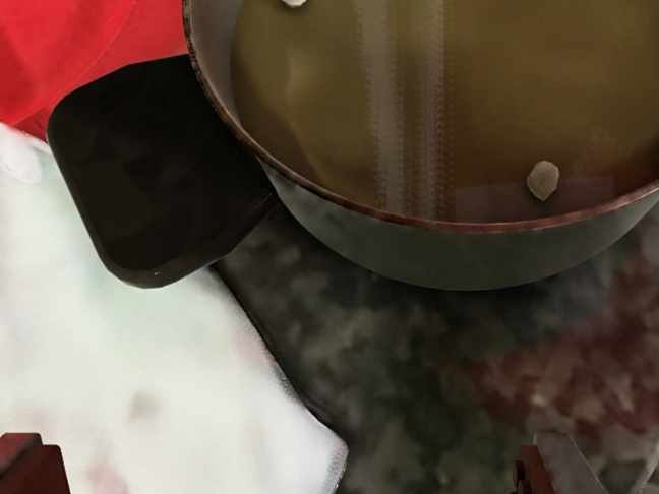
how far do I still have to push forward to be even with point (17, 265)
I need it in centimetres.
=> Around 13.6cm forward.
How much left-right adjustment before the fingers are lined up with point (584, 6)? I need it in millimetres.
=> It's 90mm right.
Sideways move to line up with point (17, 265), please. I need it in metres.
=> Looks like 0.117m left.
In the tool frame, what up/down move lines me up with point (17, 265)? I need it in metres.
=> It's 0.011m down in the gripper's frame.
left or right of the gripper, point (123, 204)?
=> Left.
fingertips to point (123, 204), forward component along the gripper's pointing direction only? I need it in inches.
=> 5.0in along the approach axis.
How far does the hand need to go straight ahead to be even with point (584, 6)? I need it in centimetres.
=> That'd be 20.2cm.
